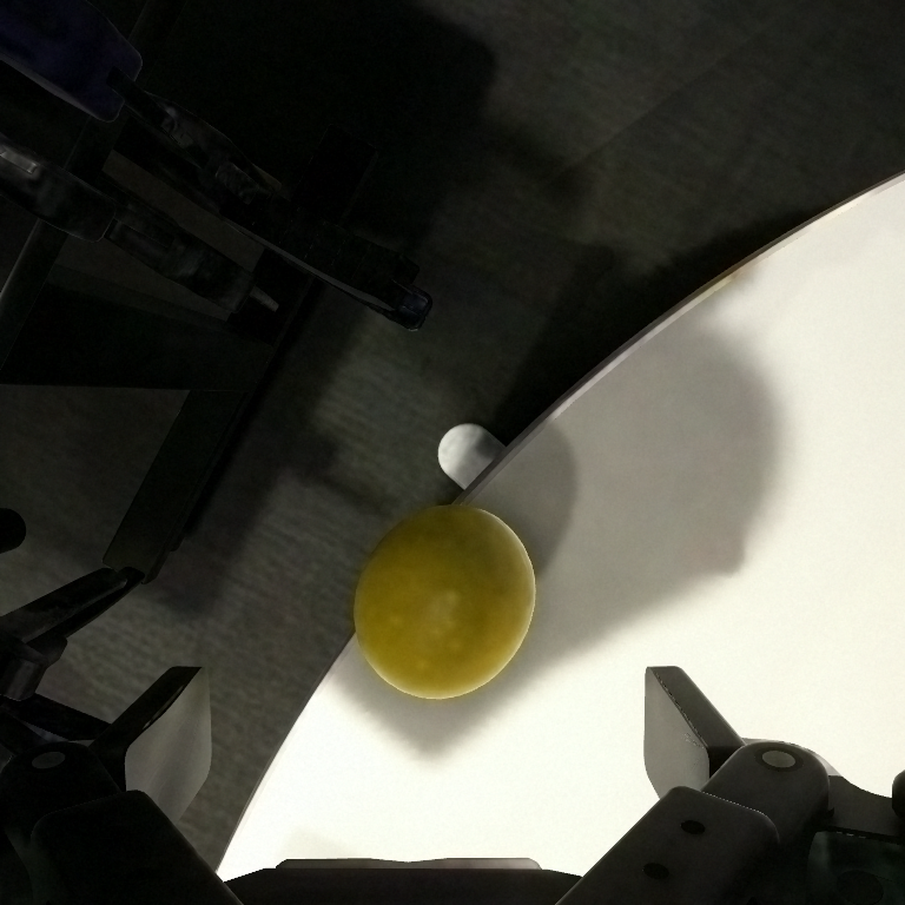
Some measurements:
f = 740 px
Input: Please give the horizontal and the vertical move that line up the jaws with the point at 643,394.
Output: Slide 0.071 m to the right and 0.063 m up.
Input: Question for the scene: gripper goes 0.03 m ahead in its facing direction — is the lemon seen at 480,586 still beyond it? Reply YES or NO.
Output: YES
Input: Checking alignment with the lemon seen at 480,586: does the arm go left or right?
Output: Right for the lemon seen at 480,586.
